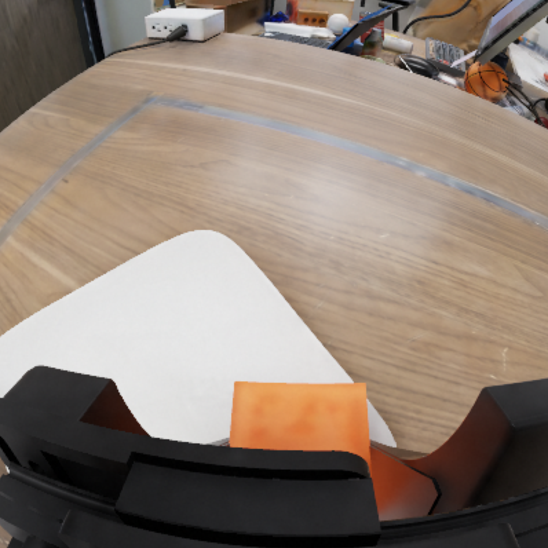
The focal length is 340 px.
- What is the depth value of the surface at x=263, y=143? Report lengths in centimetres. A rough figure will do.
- Somewhere near 33 centimetres.
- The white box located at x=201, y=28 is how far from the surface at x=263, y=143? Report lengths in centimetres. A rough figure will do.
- Roughly 34 centimetres in a straight line.
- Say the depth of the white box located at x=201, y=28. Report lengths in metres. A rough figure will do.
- I'd say 0.47 metres.
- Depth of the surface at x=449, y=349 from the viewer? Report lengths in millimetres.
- Its depth is about 208 millimetres.
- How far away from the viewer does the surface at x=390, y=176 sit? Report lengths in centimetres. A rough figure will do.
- Somewhere near 30 centimetres.
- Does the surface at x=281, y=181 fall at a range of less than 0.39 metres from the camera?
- Yes
